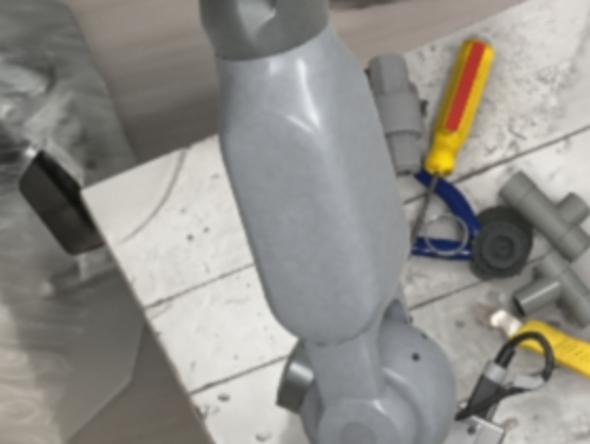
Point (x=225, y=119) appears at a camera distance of 6 feet.
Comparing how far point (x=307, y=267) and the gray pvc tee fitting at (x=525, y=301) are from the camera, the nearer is point (x=307, y=267).
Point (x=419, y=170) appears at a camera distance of 8 feet.
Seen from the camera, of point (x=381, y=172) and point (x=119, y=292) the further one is point (x=119, y=292).
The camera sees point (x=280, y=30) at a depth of 6 feet.
